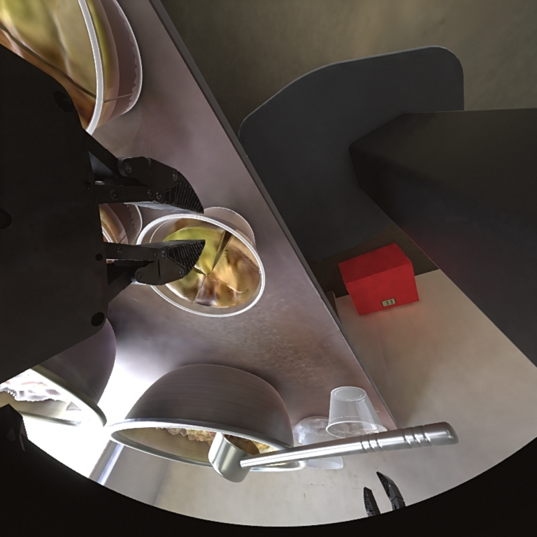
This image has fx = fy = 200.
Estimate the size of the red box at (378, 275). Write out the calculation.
Physical size: about 32.9 cm
Edge pixels: (370, 251), (389, 308)
Apparent size = sqrt((389 - 370)^2 + (308 - 251)^2) = 60 px
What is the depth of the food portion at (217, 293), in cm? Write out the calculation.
Physical size: about 5.3 cm
Edge pixels: (201, 287), (239, 303)
Apparent size = sqrt((239 - 201)^2 + (303 - 287)^2) = 41 px
Distance from the camera = focal length * physical size / apparent size = 200 * 5.3 / 41 = 25.9 cm
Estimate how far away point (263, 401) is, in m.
0.467
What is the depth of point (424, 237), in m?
0.313
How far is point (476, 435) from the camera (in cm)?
65.0
